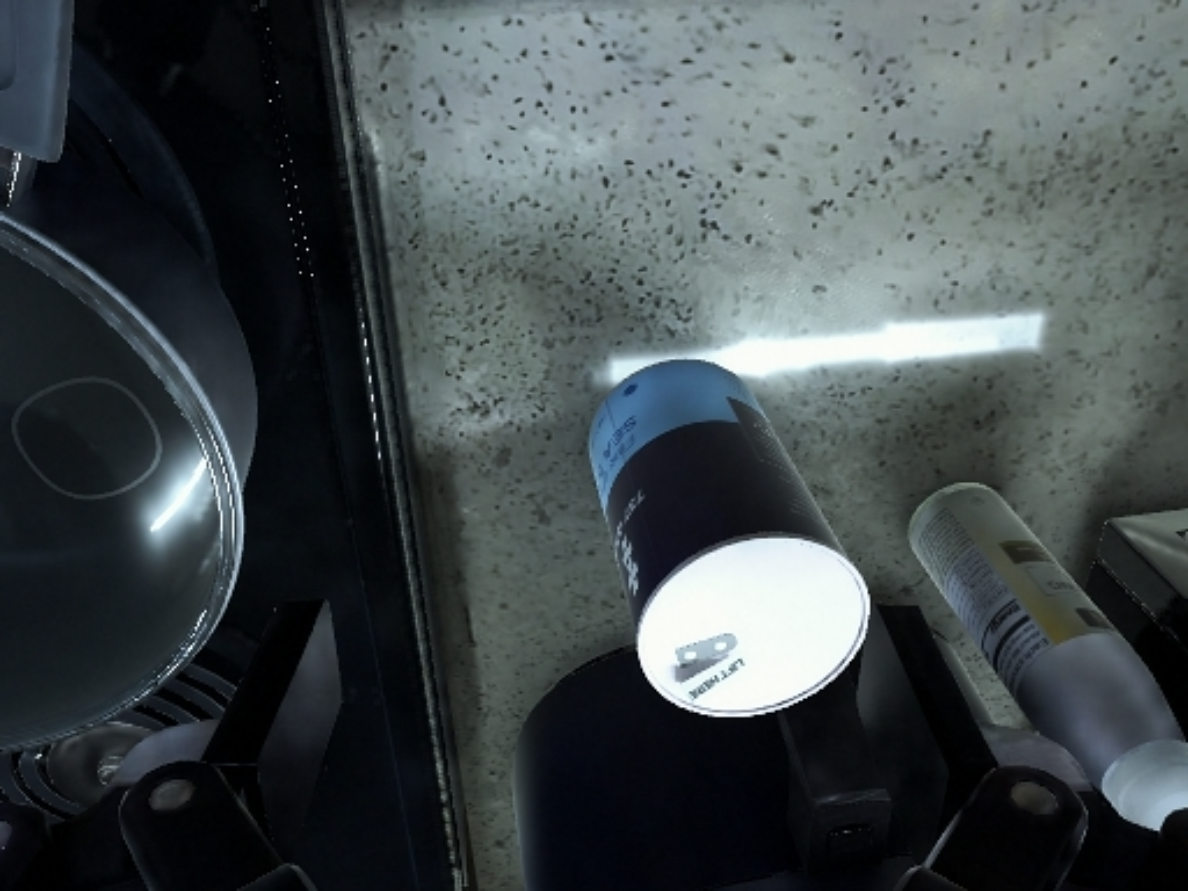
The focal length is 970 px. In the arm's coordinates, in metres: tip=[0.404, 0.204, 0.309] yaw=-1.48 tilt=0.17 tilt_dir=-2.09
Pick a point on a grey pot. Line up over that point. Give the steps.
Grey pot: pixel (161, 258)
Where the gripper would land: (506, 175)
Gap right in the image ~ -0.109 m
Gap up in the image ~ 0.008 m (measured parallel to the ground, though from here the point appears below the landing spot)
Image right, in the arm's axes = (cos(yaw), sin(yaw)) = (cos(-1.48), sin(-1.48)) = (0.091, -0.996)
Image up, in the arm's axes = (-sin(yaw), cos(yaw)) = (0.996, 0.091)
Move = gap right * image right + gap up * image up = -0.109 * (0.091, -0.996) + 0.008 * (0.996, 0.091) = (-0.002, 0.109) m
New position = tip + move = (0.404, 0.204) + (-0.002, 0.109) = (0.402, 0.313) m
Length of the move = sqrt((-0.002)**2 + 0.109**2) = 0.109 m
Lined up before moving (within 0.02 m)? 0.109 >= 0.02, so no
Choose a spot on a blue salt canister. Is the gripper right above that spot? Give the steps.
Blue salt canister: pixel (708, 490)
Where the gripper would land: (506, 175)
Gap right in the image ~ 0.064 m
Gap up in the image ~ -0.090 m
Image right, in the arm's axes = (cos(yaw), sin(yaw)) = (cos(-1.48), sin(-1.48)) = (0.091, -0.996)
Image up, in the arm's axes = (-sin(yaw), cos(yaw)) = (0.996, 0.091)
Move = gap right * image right + gap up * image up = 0.064 * (0.091, -0.996) + (-0.090) * (0.996, 0.091) = (-0.084, -0.072) m
New position = tip + move = (0.404, 0.204) + (-0.084, -0.072) = (0.320, 0.132) m
Length of the move = sqrt((-0.084)**2 + (-0.072)**2) = 0.111 m
Lined up (within 0.02 m)? 0.111 >= 0.02, so no
